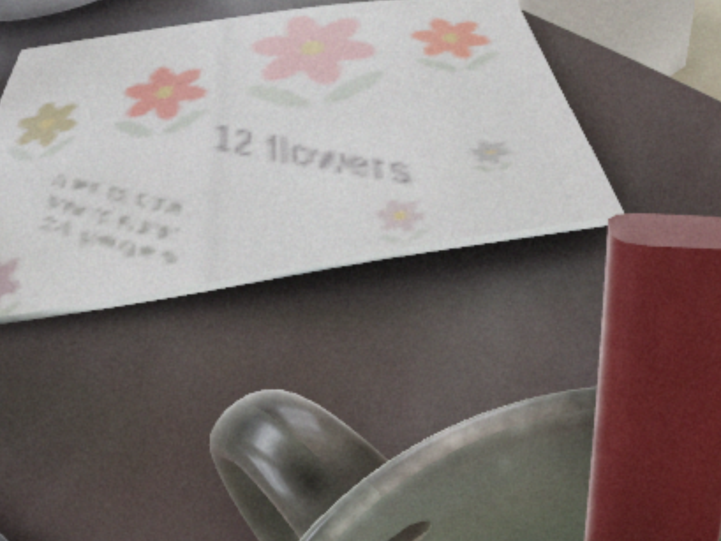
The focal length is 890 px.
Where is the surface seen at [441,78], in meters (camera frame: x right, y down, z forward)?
(0.028, -0.067, 0.306)

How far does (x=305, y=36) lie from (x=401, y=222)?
0.379 ft

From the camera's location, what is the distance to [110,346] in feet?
0.799

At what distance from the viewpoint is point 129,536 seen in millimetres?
202

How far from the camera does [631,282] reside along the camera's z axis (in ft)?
0.293

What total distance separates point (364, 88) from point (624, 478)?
0.751 feet

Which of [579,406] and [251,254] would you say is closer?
[579,406]

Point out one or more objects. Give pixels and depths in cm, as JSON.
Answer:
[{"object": "white printed brochure", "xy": [339, 127], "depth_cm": 29.1}, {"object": "dark red bar", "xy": [654, 481], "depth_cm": 9.5}]

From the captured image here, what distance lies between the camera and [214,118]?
0.301 meters

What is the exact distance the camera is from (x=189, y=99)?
311 mm

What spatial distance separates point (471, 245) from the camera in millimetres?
257

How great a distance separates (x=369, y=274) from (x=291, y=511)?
0.460 feet

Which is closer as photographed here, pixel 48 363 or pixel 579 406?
pixel 579 406

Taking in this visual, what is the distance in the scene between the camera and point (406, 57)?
31.8cm

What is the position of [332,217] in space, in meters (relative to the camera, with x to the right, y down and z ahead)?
(-0.008, -0.015, 0.259)

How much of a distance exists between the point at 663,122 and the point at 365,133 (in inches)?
4.02

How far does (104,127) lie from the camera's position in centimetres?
30.5
